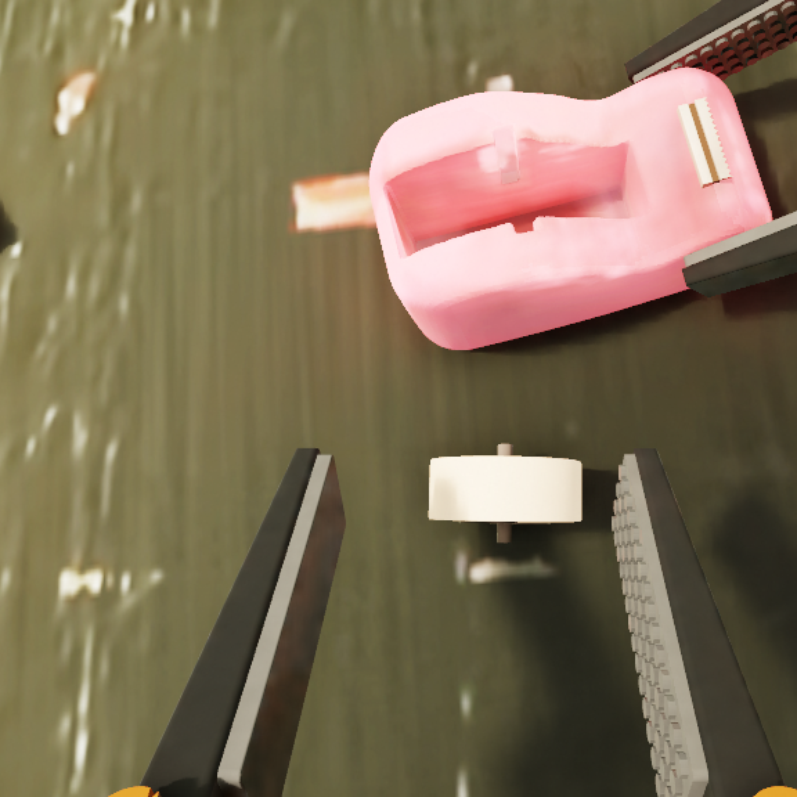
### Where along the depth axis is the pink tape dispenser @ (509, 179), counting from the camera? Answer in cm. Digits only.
19.3

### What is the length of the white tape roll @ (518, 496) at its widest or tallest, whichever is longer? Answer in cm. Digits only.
3.8

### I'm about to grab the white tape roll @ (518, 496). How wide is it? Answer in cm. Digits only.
1.5

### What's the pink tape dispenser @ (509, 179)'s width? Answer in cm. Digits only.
6.1

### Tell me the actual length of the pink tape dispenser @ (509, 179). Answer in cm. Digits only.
9.7

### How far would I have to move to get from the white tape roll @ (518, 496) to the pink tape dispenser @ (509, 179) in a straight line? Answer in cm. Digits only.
8.7

